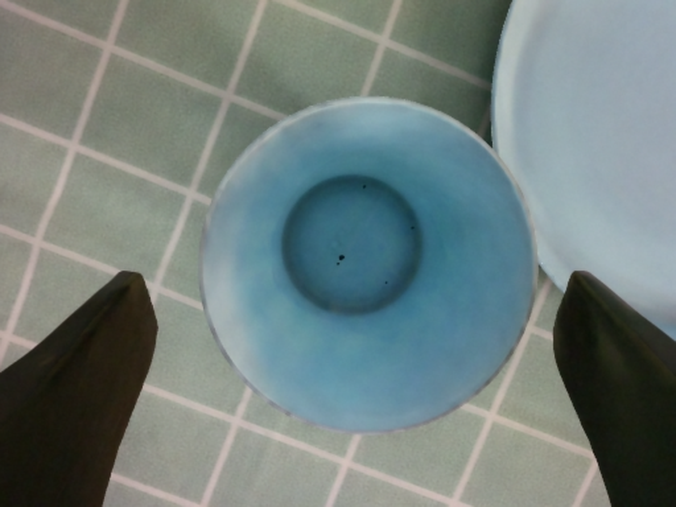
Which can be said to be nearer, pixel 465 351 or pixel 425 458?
pixel 465 351

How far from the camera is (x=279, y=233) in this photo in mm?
180

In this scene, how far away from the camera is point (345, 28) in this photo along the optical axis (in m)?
0.186

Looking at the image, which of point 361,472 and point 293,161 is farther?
point 361,472

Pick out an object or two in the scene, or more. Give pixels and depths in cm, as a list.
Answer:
- blue cup [409, 279]: 19.0 cm

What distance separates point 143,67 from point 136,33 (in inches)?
0.49

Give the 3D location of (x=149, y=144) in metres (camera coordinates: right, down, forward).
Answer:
(-0.070, -0.041, 0.188)

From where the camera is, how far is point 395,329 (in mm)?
168

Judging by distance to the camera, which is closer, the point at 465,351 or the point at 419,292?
the point at 465,351

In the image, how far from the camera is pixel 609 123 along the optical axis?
0.612 ft

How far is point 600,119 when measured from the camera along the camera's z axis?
0.611 ft

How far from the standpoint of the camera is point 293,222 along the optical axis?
0.189 m

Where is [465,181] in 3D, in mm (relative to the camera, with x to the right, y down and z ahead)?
(33, -19, 131)

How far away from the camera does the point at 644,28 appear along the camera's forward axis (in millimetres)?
184

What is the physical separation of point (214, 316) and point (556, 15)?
16.1cm

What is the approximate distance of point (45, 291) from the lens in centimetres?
19.2

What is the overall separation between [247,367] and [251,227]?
0.045 meters

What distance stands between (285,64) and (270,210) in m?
0.063
